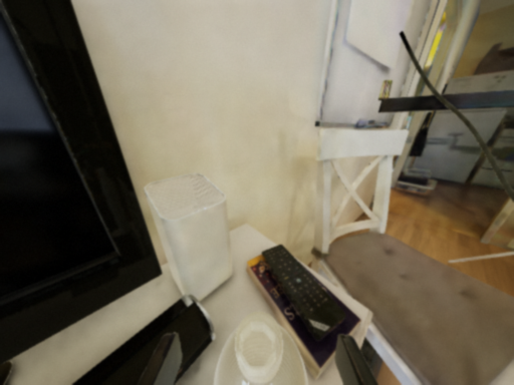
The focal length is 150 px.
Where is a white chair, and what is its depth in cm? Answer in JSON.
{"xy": [391, 144], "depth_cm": 60.9}
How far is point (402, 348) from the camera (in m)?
0.342
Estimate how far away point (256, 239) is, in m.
0.440
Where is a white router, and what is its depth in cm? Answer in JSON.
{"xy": [189, 210], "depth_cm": 22.5}
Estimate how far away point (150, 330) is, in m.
0.180
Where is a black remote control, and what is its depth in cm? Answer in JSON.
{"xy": [319, 321], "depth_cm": 20.9}
